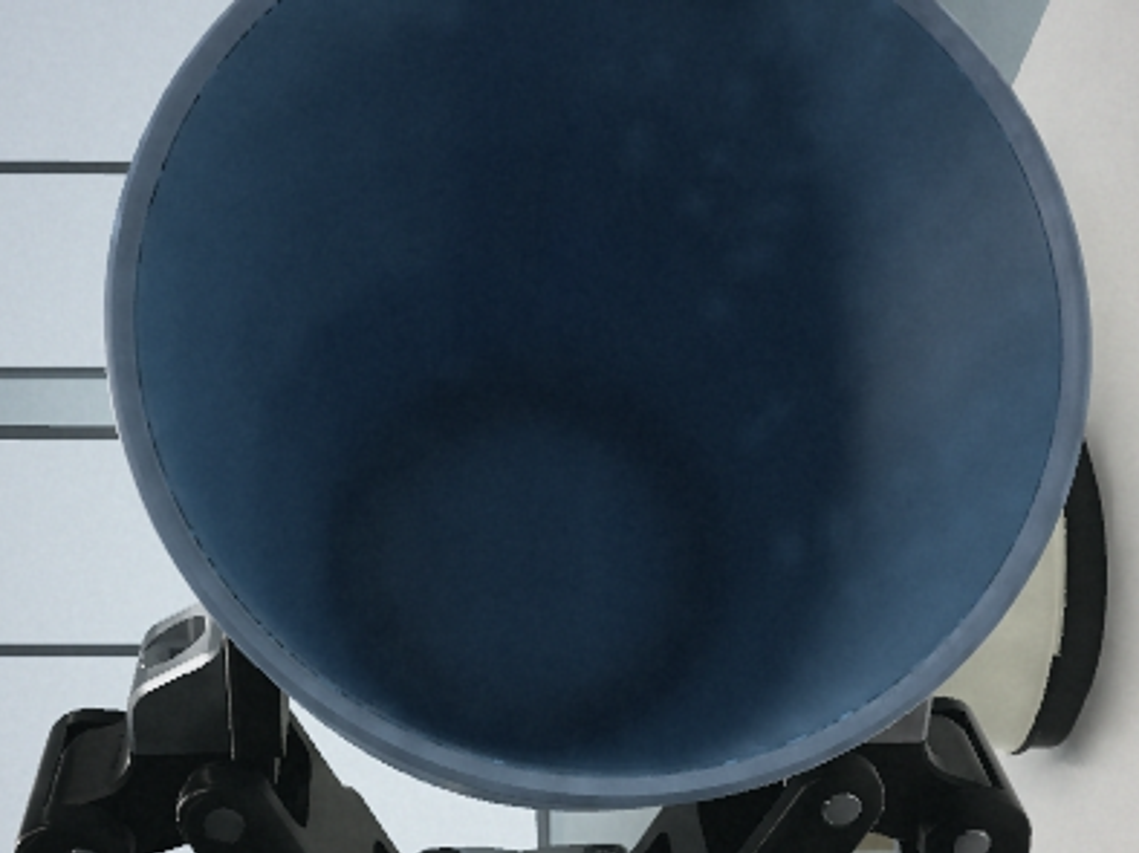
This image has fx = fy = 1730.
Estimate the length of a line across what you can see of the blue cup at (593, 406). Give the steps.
Physical size: about 7.5 cm
Edges: (113, 406), (1089, 406)
Size in pixels = 1089 - 113 = 976 px
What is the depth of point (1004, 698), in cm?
60.4
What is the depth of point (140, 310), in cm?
13.1
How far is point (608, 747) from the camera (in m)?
0.214
